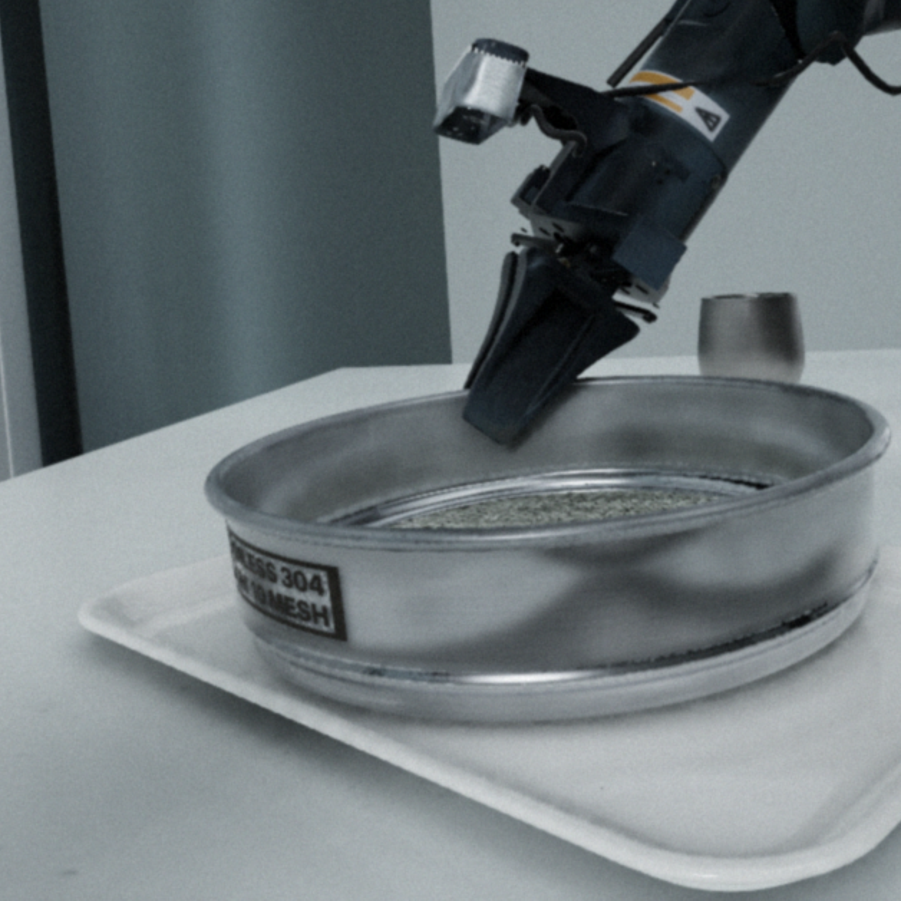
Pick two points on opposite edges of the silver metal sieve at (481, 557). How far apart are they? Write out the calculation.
Real size ≈ 17.1 cm
Edges: (235, 583), (874, 517)
Apparent size = √((874 - 235)² + (583 - 517)²) = 642 px
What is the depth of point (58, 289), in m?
1.407
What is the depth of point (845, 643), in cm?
28.7
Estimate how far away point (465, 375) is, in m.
1.034
